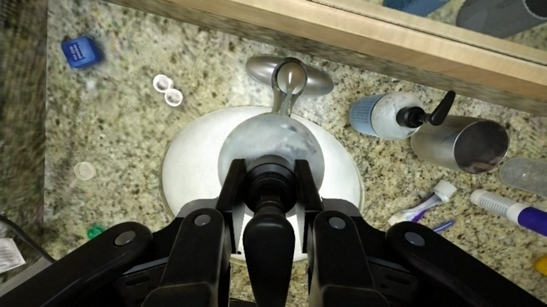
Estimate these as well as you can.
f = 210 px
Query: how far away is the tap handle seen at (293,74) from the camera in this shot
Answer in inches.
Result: The depth is 11.6 inches.
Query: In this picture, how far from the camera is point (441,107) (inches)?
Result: It's roughly 8.4 inches from the lens.
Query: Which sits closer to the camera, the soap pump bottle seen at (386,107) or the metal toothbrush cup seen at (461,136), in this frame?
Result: Pretty sure it's the soap pump bottle.
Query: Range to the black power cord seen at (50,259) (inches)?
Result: 16.6 inches.
